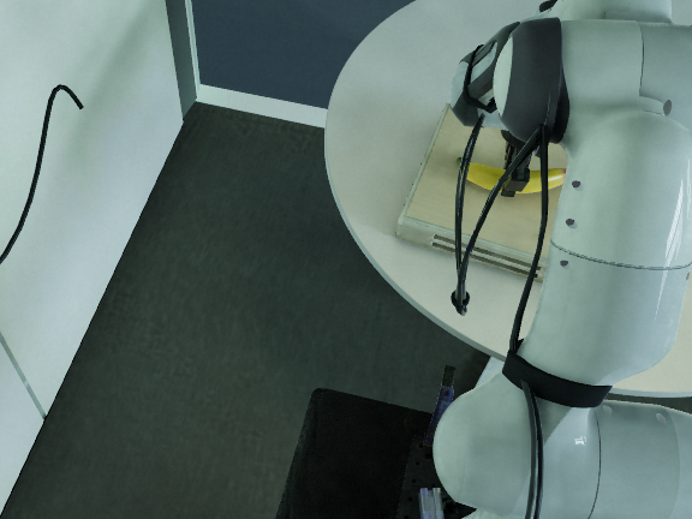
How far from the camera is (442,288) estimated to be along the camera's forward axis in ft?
4.548

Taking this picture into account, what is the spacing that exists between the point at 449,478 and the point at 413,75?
1077mm

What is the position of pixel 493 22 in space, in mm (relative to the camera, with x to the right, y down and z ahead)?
(298, -481, 1771)

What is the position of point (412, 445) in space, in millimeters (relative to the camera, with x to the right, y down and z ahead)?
(89, 248, 1162)

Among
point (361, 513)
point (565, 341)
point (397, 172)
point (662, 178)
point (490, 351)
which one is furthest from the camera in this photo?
point (397, 172)

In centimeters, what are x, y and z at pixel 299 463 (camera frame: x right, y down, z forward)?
(-6.2, 27.2, 115.3)

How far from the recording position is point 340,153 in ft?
5.063

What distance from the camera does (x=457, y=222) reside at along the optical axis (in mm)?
1086

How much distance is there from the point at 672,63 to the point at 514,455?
34.2 cm

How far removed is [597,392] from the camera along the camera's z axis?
69.1 cm

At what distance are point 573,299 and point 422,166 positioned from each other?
79.7 cm

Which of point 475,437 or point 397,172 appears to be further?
point 397,172

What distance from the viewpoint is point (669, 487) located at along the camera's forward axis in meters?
0.715

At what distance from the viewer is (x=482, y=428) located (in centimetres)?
72.5

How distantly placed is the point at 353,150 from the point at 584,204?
90.2 cm

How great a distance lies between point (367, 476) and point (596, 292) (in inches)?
22.15

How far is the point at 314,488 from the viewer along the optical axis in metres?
1.134

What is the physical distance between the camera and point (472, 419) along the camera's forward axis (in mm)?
733

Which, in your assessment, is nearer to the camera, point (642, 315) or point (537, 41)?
point (642, 315)

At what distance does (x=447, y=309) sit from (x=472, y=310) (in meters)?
0.040

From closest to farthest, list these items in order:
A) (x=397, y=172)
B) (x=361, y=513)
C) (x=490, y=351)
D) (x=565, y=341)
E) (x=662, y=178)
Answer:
(x=662, y=178) < (x=565, y=341) < (x=361, y=513) < (x=490, y=351) < (x=397, y=172)

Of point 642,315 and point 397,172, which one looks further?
point 397,172

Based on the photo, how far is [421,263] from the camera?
1.413 meters
